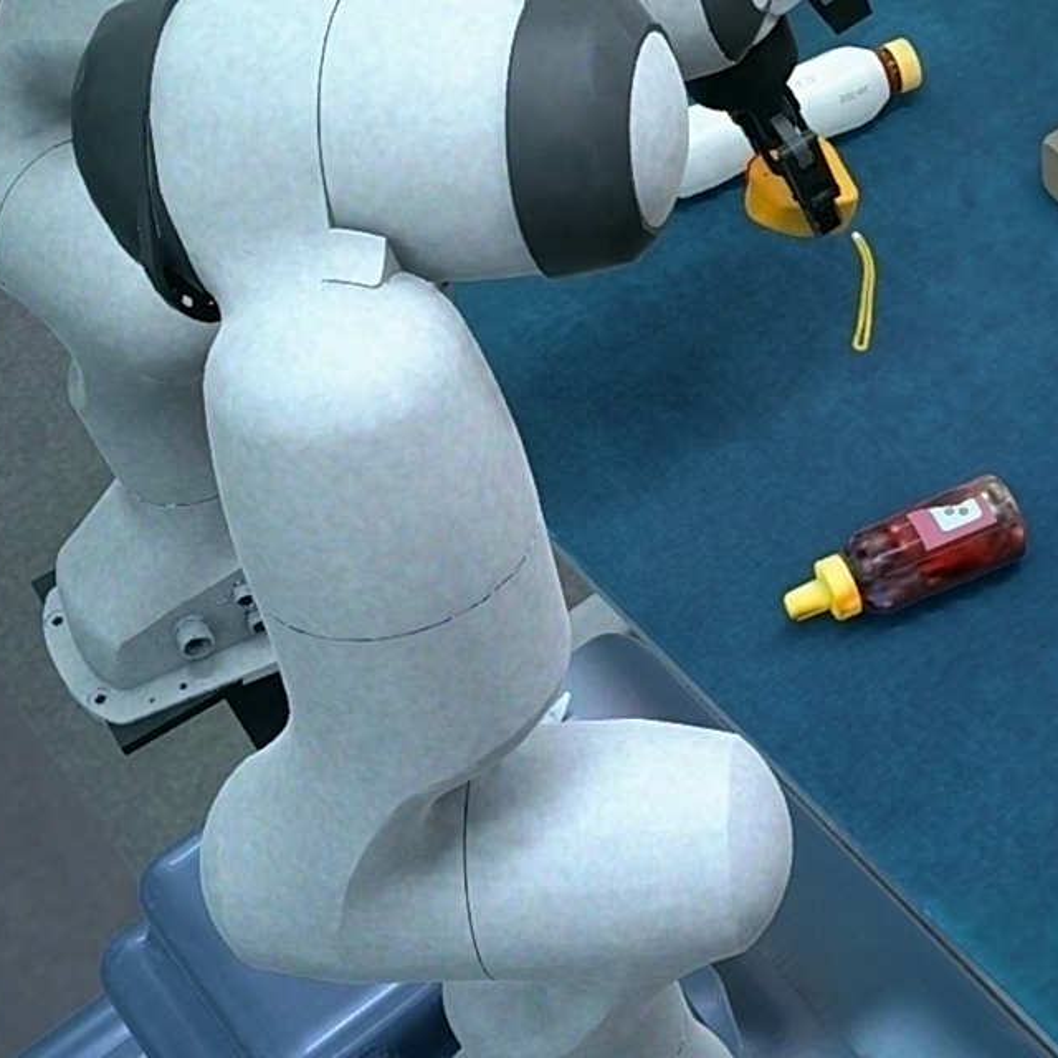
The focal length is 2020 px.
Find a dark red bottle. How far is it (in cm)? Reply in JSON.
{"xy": [933, 552], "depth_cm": 130.1}
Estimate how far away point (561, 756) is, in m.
0.85
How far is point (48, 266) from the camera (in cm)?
108.4
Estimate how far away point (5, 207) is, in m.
1.10
